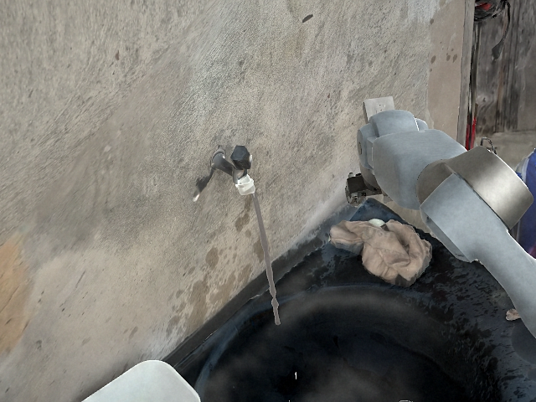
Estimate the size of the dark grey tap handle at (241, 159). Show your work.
Physical size ≈ 3.2 cm
Endpoints: (241, 145), (241, 168)
Size in pixels = 168 − 145 = 23 px
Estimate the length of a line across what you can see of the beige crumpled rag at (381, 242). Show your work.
Physical size ≈ 9.4 cm
Endpoints: (363, 267), (398, 222)
Size in pixels = √((398 − 363)² + (267 − 222)²) = 57 px
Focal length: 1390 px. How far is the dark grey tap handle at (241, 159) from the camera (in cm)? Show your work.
Distance from the camera = focal length × physical size / size in pixels = 1390 × 3.2 / 23 = 193.4 cm
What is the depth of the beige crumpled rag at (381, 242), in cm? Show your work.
Distance from the camera = focal length × physical size / size in pixels = 1390 × 9.4 / 57 = 229.2 cm
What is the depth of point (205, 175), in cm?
192.0
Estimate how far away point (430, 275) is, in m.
2.209
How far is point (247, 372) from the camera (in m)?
2.163
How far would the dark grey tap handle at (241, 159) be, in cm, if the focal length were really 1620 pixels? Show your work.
Distance from the camera = focal length × physical size / size in pixels = 1620 × 3.2 / 23 = 225.4 cm
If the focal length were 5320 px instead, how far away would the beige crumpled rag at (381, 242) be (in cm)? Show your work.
Distance from the camera = focal length × physical size / size in pixels = 5320 × 9.4 / 57 = 877.3 cm
